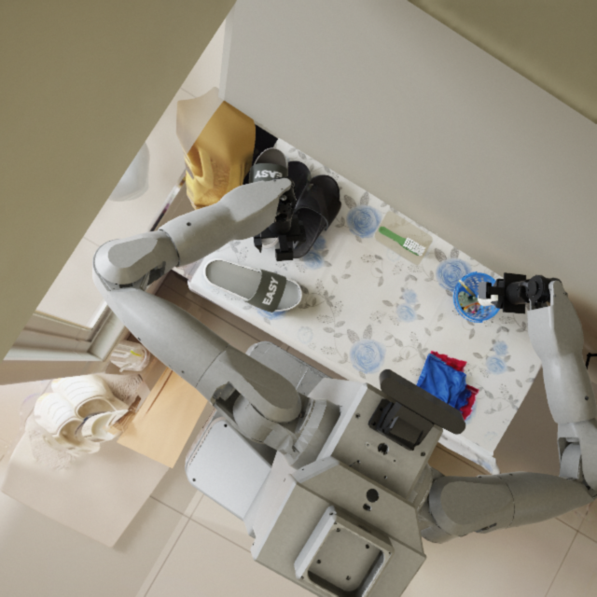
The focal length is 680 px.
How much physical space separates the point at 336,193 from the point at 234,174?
1.020ft

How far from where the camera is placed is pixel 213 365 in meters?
1.342

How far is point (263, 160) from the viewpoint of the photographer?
1.962 metres

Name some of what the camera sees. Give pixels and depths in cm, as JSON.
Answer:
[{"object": "green scrub brush", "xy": [405, 244], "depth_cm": 202.1}]

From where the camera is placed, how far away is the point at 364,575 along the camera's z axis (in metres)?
1.186

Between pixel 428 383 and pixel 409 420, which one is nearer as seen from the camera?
pixel 409 420

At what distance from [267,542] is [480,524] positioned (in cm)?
47.2

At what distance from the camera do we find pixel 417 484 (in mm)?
1344

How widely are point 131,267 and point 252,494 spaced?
33.29 inches

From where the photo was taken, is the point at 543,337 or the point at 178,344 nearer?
the point at 178,344

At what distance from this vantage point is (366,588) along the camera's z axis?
114.8cm

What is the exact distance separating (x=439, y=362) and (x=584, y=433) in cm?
52.3

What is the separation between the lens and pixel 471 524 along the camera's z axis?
136.7cm

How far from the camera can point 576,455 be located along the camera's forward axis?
1.579 meters

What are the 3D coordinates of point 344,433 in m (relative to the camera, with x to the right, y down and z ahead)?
(0.087, 0.254, 1.283)

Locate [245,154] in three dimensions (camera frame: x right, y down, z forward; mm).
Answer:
(-150, -411, 1939)

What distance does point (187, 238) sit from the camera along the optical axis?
1.463m

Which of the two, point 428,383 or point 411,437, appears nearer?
point 411,437
